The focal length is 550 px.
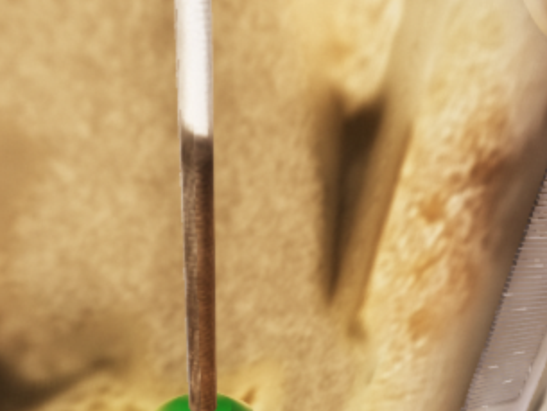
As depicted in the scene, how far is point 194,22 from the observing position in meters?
0.090

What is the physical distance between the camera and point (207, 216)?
3.86 inches

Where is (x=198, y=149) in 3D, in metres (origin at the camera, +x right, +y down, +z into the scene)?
(-0.013, -0.009, 0.095)

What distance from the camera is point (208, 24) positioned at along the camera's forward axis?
0.091 m

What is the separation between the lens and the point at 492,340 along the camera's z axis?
0.184m

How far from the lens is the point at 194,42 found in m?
0.091

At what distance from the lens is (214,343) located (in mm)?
106

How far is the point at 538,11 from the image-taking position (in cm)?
14.6

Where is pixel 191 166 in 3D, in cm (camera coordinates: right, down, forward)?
(-1.5, -0.6, 9.5)

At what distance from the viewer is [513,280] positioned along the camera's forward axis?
0.181 meters
